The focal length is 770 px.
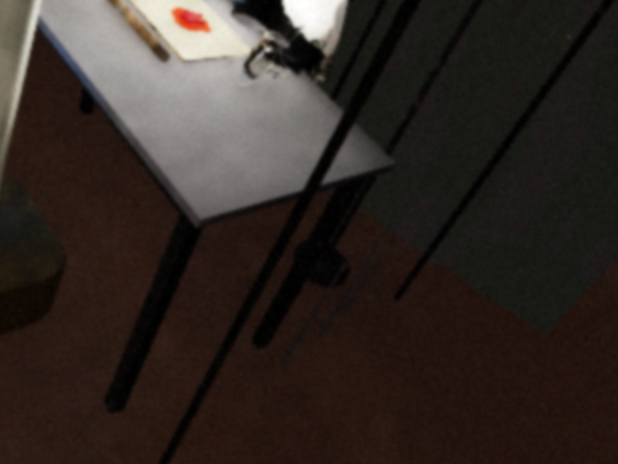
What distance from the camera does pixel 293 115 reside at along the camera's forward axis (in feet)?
6.08

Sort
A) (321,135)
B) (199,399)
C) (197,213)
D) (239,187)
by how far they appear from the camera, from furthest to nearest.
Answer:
(321,135) → (199,399) → (239,187) → (197,213)

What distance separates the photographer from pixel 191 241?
5.154ft

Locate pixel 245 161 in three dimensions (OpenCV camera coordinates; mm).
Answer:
(-137, -152, 1653)

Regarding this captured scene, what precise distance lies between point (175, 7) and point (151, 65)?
0.968ft

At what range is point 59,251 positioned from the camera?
77.30 inches

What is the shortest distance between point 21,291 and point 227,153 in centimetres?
64.2

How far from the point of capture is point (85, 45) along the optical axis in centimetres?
172.2

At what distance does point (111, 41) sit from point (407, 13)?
0.92 m

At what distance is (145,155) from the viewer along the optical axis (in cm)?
155.3

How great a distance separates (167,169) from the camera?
1534 mm

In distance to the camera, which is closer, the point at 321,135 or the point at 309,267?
the point at 321,135

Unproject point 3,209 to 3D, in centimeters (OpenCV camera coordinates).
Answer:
(-80.1, -5.9, 198.2)

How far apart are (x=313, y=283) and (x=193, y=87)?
1002 mm

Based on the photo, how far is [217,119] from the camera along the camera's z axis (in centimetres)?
172.0

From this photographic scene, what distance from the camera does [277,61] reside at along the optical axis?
6.117 ft

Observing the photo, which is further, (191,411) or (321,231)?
(321,231)
